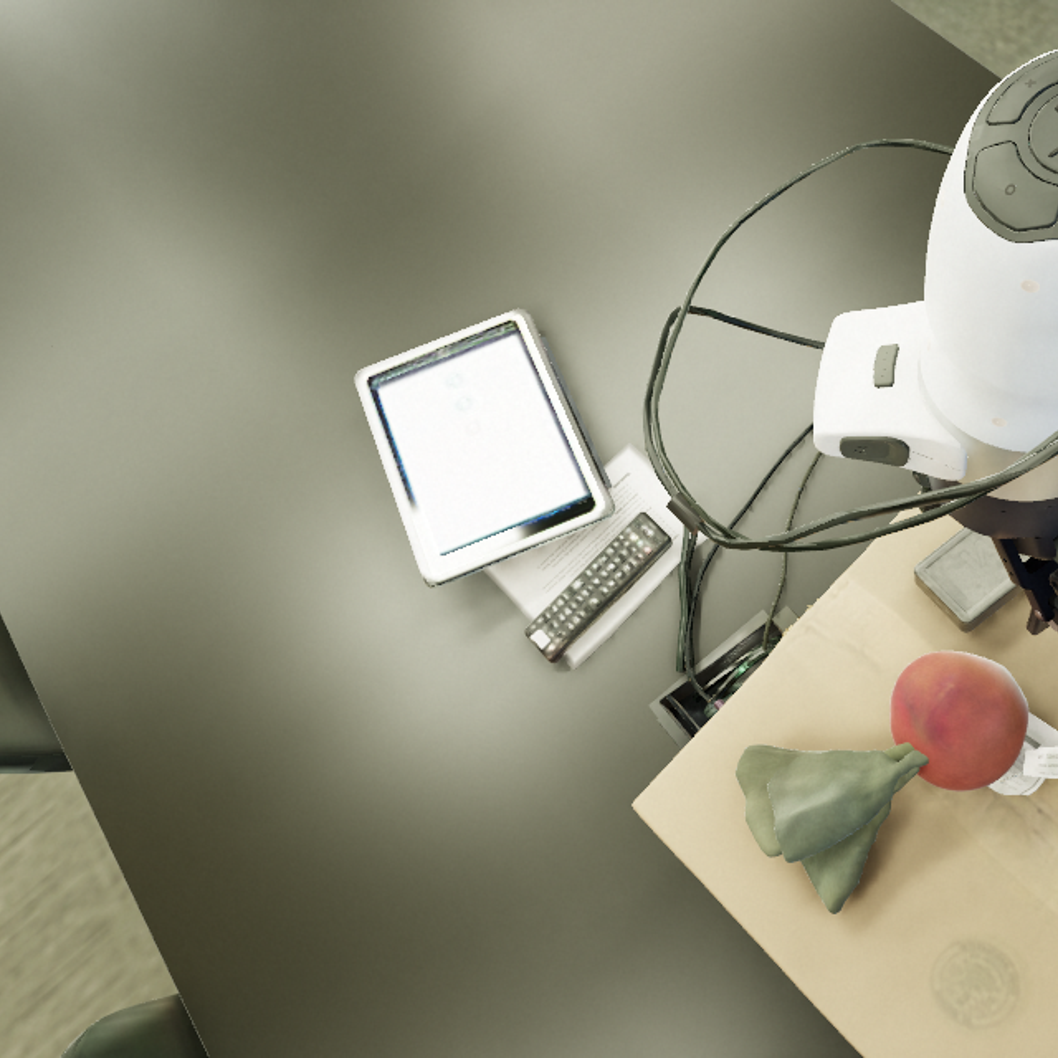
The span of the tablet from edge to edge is 20.4 cm.
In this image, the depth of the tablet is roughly 123.1 cm.
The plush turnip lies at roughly 72.1 cm from the camera.
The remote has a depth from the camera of 114.4 cm.
